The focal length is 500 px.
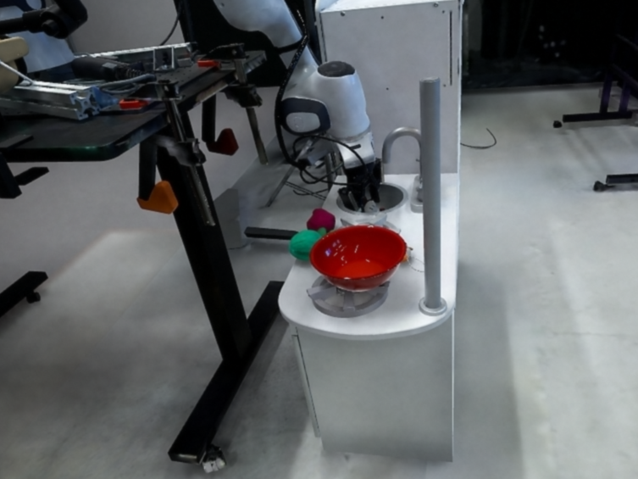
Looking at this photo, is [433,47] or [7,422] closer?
[433,47]

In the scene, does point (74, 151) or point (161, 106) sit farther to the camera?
point (161, 106)

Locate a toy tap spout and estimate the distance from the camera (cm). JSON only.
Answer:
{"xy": [390, 136], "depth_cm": 103.3}

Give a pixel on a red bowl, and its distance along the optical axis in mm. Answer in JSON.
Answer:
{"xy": [335, 261], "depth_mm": 861}

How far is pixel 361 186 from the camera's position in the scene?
1095 millimetres

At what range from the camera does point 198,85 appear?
92.9 centimetres

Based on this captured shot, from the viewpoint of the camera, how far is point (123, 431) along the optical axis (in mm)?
1221

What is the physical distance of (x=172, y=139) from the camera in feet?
2.755

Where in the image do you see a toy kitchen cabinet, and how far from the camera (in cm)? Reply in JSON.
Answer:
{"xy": [308, 396], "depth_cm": 99.8}

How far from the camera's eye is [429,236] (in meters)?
0.699

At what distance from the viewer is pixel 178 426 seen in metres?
1.209

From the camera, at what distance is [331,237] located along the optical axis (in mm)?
864

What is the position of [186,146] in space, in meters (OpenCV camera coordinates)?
(-0.211, -0.150, 0.820)

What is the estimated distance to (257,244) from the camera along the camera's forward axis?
1.882 metres

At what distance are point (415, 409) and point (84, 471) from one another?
76.0 cm

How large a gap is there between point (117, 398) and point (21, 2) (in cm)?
92.0

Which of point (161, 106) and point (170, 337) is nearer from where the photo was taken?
point (161, 106)

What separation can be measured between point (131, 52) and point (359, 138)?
1.588ft

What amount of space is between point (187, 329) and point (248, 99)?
77.8cm

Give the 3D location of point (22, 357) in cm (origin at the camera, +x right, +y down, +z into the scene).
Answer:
(-86.8, 34.8, 152.2)
